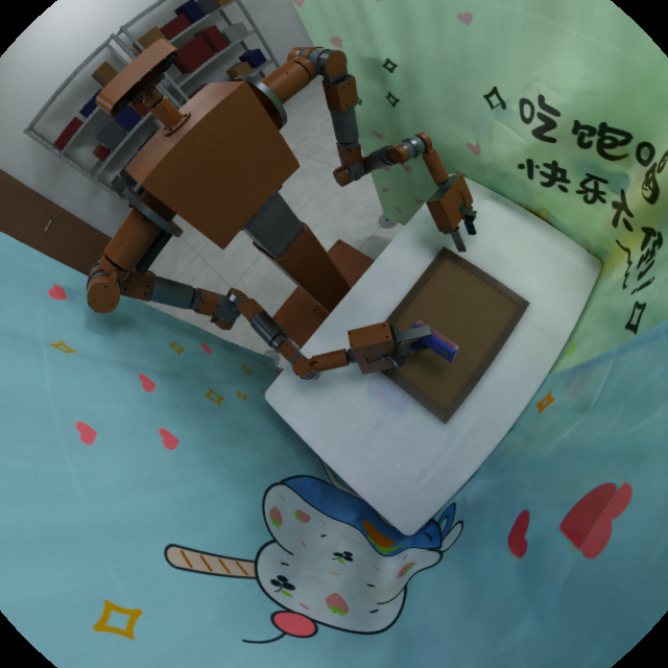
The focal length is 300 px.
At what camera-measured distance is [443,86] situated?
1.833 ft

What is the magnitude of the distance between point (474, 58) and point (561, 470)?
0.792 m

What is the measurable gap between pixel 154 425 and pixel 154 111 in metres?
0.574

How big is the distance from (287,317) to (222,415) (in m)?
0.876

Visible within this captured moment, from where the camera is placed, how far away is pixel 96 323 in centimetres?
52.9

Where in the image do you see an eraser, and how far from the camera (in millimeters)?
(438, 347), 618 millimeters

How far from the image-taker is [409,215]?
4.790 feet

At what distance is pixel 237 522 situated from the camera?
42.6cm

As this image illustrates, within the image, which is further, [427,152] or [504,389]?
[504,389]

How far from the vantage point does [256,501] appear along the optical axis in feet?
1.673

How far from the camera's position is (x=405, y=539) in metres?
0.646

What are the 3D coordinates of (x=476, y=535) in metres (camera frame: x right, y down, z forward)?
(0.232, 0.328, 0.370)

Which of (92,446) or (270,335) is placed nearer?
(92,446)

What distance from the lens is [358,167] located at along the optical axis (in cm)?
81.6

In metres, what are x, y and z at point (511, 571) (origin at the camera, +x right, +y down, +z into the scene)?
(0.209, 0.279, 0.227)

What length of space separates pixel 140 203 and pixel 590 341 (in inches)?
39.28

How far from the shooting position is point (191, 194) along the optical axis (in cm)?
48.2
